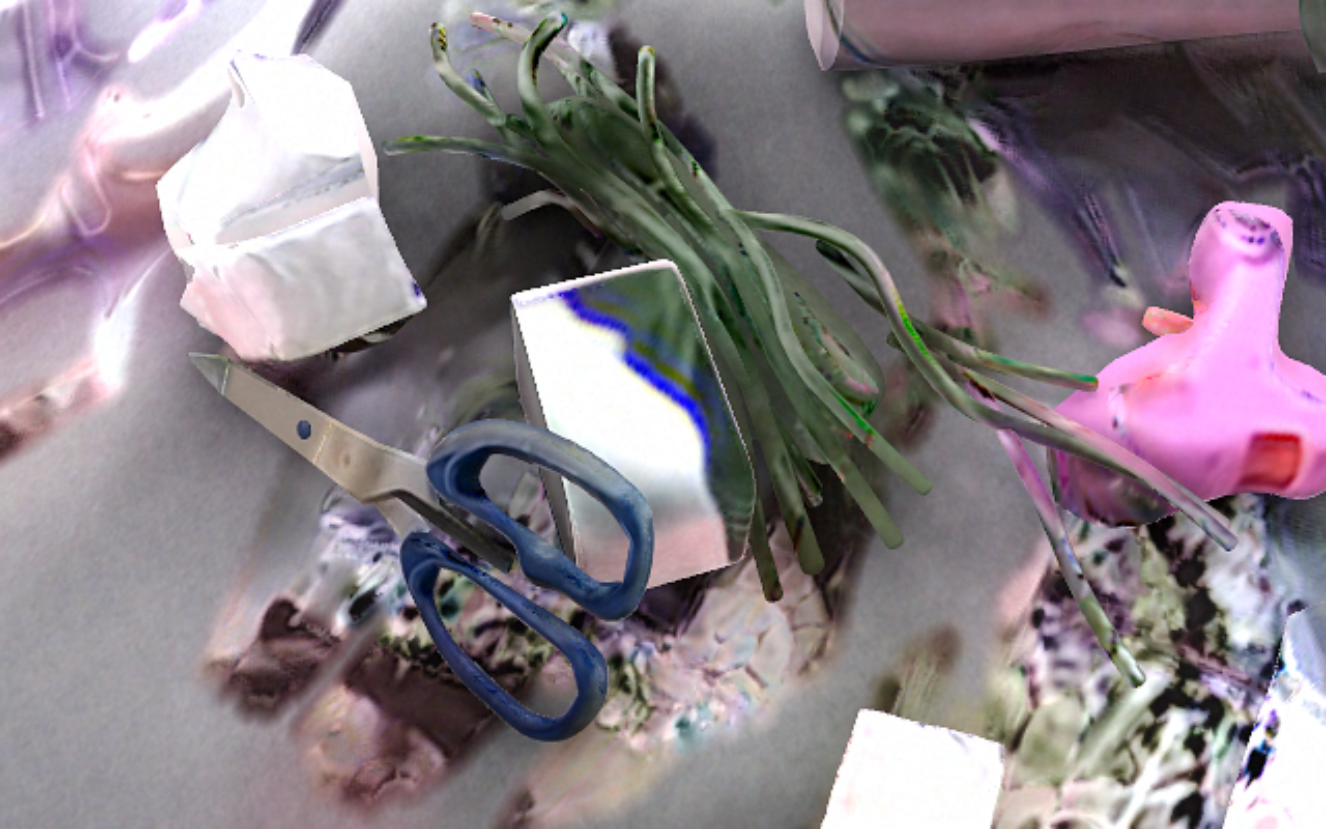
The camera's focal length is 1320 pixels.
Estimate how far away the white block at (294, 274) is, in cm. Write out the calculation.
Physical span ~ 3.8 cm
Edge pixels: (282, 230), (317, 354)
Apparent span = sqrt((317 - 282)**2 + (354 - 230)**2) = 129 px
Depth = focal length * physical span / apparent span = 1320 * 3.8 / 129 = 38.9 cm
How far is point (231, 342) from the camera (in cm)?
41.1
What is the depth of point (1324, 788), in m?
0.341
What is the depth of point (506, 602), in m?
0.359
